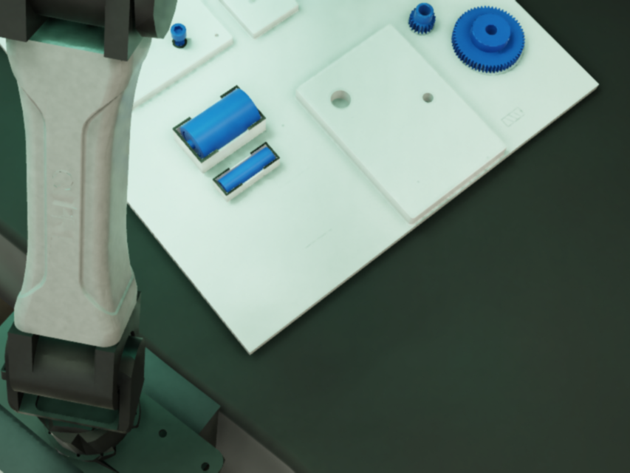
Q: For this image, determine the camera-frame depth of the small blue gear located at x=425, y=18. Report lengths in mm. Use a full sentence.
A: The estimated depth of the small blue gear located at x=425, y=18 from the camera is 855 mm.
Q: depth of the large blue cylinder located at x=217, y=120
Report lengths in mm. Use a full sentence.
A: The camera sees the large blue cylinder located at x=217, y=120 at a depth of 795 mm.
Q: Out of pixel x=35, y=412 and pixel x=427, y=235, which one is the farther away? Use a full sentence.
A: Between pixel x=35, y=412 and pixel x=427, y=235, the more distant from the lens is pixel x=427, y=235.
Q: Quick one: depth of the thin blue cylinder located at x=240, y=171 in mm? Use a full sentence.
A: The thin blue cylinder located at x=240, y=171 lies at roughly 800 mm from the camera.
